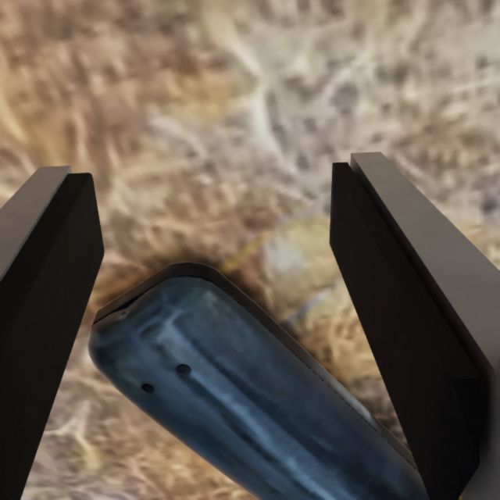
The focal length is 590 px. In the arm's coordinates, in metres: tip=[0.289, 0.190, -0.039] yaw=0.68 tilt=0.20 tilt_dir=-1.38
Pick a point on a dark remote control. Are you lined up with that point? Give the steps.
Dark remote control: at (191, 381)
Going straight down, the gripper lands at: (235, 68)
Offset right in the image ≈ -0.012 m
Offset up in the image ≈ -0.071 m
Image right, in the arm's axes = (cos(yaw), sin(yaw)) = (cos(0.68), sin(0.68)) = (0.778, 0.629)
Image up, in the arm's axes = (-sin(yaw), cos(yaw)) = (-0.629, 0.778)
Move = offset right × image right + offset up × image up = -0.012 × (0.778, 0.629) + (-0.071) × (-0.629, 0.778) = (0.035, -0.063) m
New position = tip + move = (0.289, 0.190) + (0.035, -0.063) = (0.324, 0.127) m
Distance to move = √(0.035² + (-0.063)²) = 0.072 m
Lined up (within 0.02 m)? 0.072 ≥ 0.02, so no
